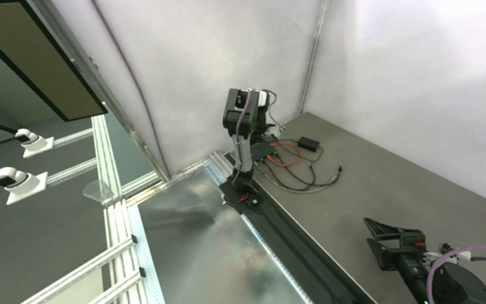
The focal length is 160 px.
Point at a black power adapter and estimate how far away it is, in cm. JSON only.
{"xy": [308, 144], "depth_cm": 90.3}
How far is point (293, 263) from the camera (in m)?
0.546
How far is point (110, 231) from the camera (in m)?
0.662
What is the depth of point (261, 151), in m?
0.900
